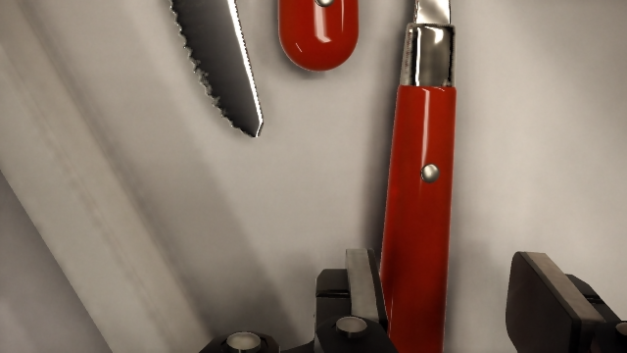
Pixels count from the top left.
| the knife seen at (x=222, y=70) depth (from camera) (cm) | 16 |
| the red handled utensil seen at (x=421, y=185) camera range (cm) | 17 |
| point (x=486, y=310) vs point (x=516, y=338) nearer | point (x=516, y=338) |
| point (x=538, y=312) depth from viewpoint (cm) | 15 |
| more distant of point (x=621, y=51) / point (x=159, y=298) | point (x=621, y=51) |
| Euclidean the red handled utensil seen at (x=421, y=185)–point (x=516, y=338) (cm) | 4 |
